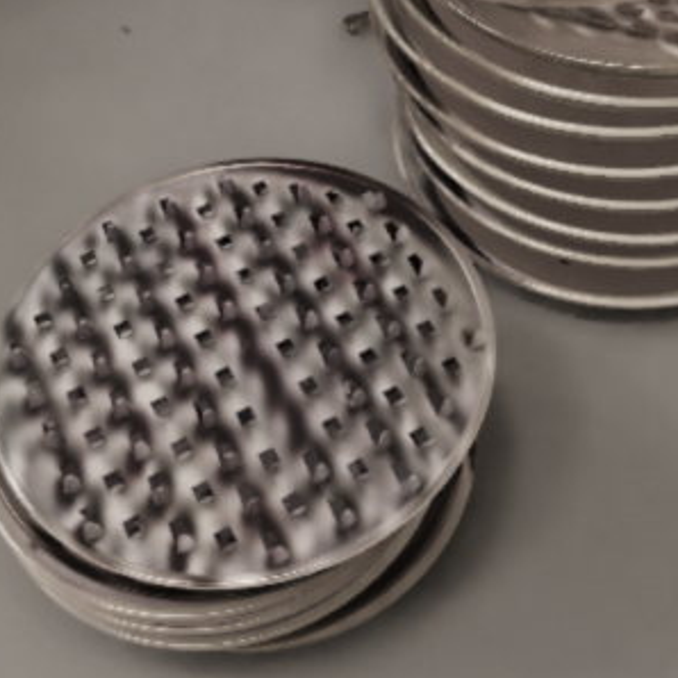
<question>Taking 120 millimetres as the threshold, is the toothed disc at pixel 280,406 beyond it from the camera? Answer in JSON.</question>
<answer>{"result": true}</answer>
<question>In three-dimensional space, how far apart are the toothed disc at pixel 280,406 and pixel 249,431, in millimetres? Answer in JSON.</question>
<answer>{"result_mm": 9}</answer>
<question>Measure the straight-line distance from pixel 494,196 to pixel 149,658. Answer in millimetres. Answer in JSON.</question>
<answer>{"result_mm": 162}</answer>
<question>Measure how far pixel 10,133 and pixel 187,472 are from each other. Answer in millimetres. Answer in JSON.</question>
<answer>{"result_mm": 205}</answer>
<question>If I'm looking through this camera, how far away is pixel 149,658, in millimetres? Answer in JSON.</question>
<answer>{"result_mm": 305}</answer>
